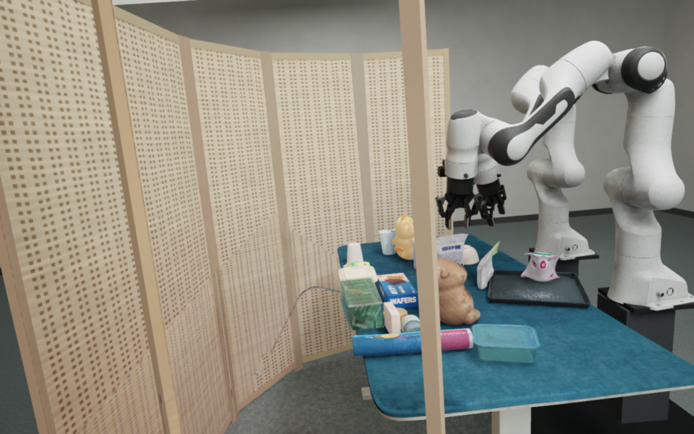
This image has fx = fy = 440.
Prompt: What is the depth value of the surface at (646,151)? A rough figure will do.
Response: 1.18 m

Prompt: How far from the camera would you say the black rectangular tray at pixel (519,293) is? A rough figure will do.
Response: 1.41 m

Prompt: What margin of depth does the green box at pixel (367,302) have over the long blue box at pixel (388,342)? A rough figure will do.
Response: 0.16 m

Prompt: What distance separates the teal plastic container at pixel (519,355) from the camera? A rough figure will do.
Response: 1.00 m

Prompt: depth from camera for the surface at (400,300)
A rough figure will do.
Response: 1.36 m

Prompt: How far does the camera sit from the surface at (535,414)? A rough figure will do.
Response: 1.75 m

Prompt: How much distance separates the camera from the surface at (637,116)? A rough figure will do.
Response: 1.19 m

